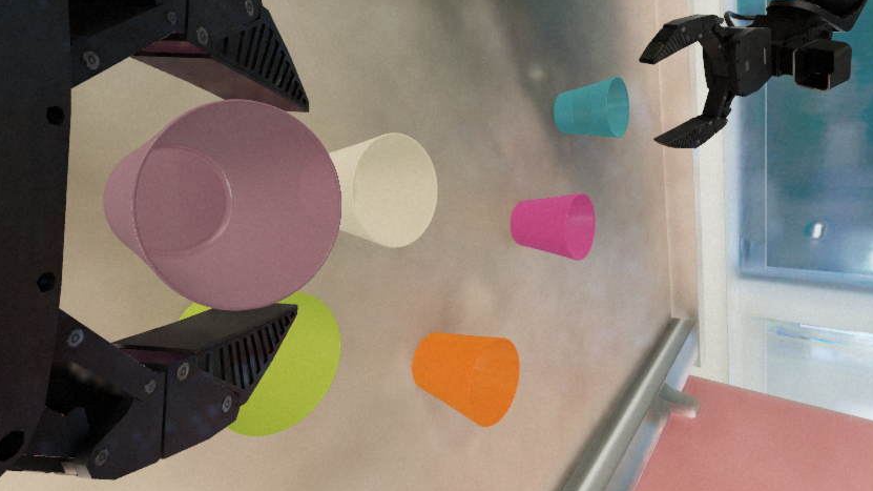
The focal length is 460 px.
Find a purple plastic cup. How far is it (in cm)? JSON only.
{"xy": [232, 223], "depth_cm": 24.9}
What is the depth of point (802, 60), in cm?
55.7
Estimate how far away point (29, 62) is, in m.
0.064
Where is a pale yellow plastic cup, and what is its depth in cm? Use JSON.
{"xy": [396, 185], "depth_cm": 37.6}
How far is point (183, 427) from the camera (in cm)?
12.4
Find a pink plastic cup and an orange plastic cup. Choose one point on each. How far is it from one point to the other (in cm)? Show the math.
Pink plastic cup: at (563, 238), depth ≈ 52.2 cm
Orange plastic cup: at (465, 379), depth ≈ 40.1 cm
Difference across the image ≈ 16.0 cm
Depth difference = 52.2 − 40.1 = 12.1 cm
Straight-line distance = √(difference across the image² + depth difference²) = √(16.0² + 12.1²) = 20.1 cm
